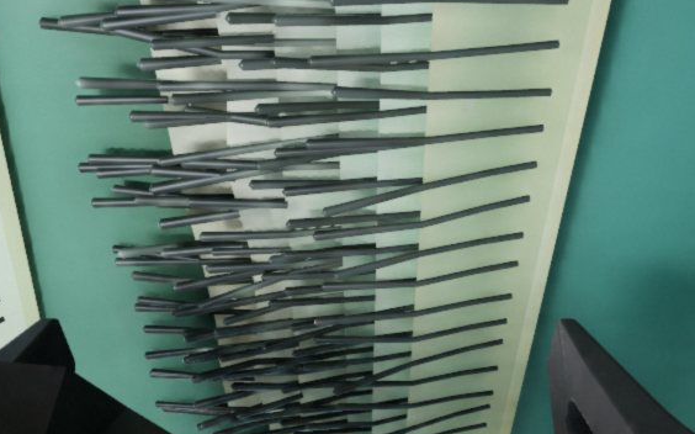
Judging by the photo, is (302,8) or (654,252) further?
(654,252)

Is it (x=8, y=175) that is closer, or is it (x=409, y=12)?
(x=409, y=12)

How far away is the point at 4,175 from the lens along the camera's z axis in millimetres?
153

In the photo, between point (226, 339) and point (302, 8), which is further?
point (226, 339)

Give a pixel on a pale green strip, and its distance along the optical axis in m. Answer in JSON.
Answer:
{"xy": [507, 56], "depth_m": 0.125}

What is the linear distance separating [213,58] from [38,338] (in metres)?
0.057

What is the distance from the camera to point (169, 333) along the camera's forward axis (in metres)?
0.181

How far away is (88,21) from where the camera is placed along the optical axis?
125 mm

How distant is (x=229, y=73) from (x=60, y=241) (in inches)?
2.64

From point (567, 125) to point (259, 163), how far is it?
58 mm

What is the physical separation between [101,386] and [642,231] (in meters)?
0.146

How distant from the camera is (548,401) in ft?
0.658

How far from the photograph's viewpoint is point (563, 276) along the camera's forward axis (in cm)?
17.1

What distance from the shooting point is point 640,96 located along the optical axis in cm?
14.1

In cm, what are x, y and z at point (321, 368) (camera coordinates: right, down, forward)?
(-0.6, 3.6, 17.2)

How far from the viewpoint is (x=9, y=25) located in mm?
136

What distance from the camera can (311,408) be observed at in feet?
0.598

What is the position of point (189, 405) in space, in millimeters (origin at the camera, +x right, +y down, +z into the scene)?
(-44, 53, 203)
